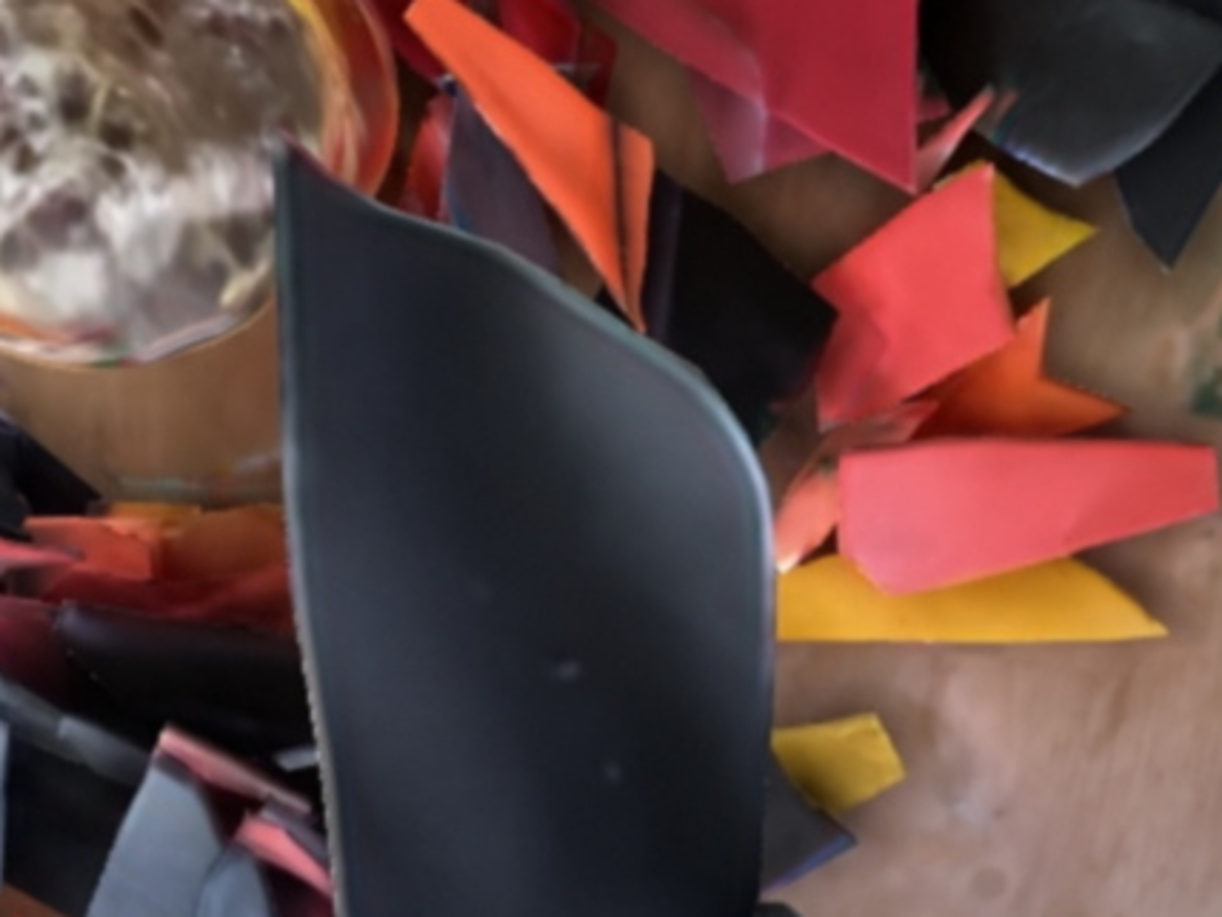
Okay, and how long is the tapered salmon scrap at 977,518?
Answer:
69 millimetres
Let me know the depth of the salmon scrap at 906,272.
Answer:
229 millimetres
